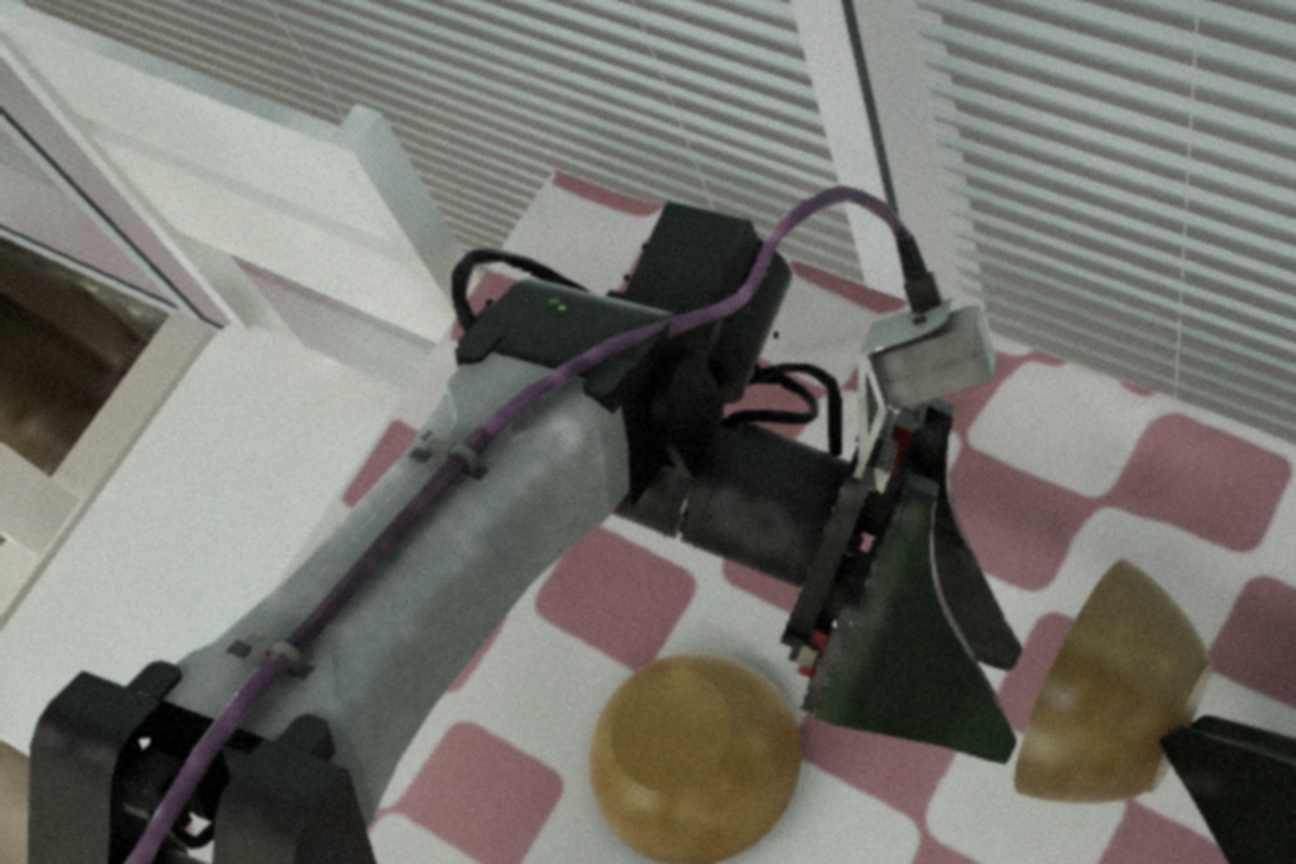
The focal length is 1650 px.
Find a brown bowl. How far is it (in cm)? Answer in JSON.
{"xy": [1095, 743], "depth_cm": 71.0}
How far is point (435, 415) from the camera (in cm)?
56.3
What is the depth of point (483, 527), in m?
0.525
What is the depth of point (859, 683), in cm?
63.1
